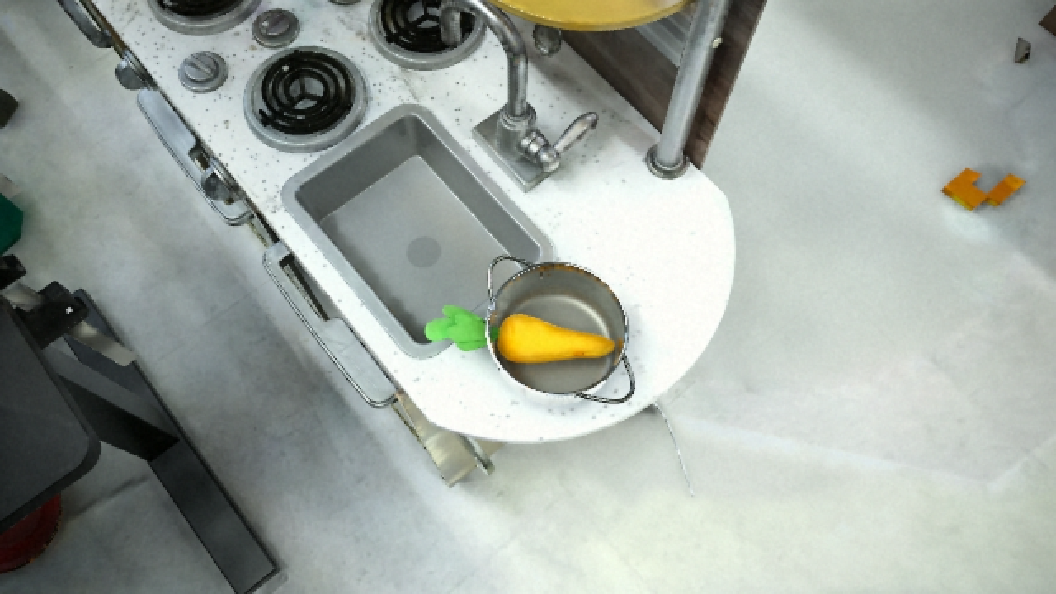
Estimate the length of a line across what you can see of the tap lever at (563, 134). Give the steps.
Actual size ≈ 7.1 cm
Edge pixels: (536, 163), (585, 113)
Size in pixels = sqrt((585 - 536)^2 + (163 - 113)^2) = 70 px
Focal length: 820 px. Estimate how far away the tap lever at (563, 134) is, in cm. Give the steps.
Depth = focal length * actual size / size in pixels = 820 * 7.1 / 70 = 83.2 cm
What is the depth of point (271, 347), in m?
1.39
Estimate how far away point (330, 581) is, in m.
1.25
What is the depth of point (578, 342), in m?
0.77
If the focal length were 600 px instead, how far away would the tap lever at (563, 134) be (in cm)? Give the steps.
Depth = focal length * actual size / size in pixels = 600 * 7.1 / 70 = 60.9 cm
